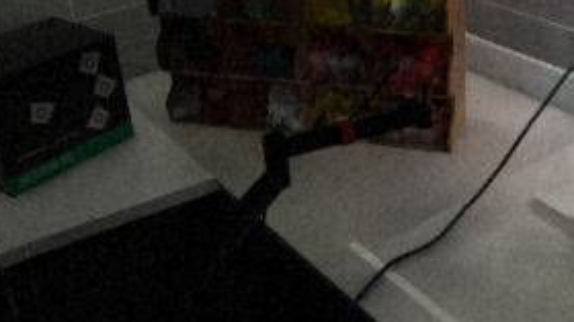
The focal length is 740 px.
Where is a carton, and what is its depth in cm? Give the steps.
Pixel: (44, 111)
Edge pixels: (11, 31), (60, 174)
Size in pixels = sqrt((60 - 11)**2 + (174 - 31)**2) = 151 px
Actual size ~ 33.8 cm
Depth = focal length * actual size / size in pixels = 740 * 33.8 / 151 = 165.6 cm
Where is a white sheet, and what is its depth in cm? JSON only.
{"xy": [558, 199], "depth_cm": 140.0}
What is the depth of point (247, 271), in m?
1.606
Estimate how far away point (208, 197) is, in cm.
159.6
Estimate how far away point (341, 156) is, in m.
1.599
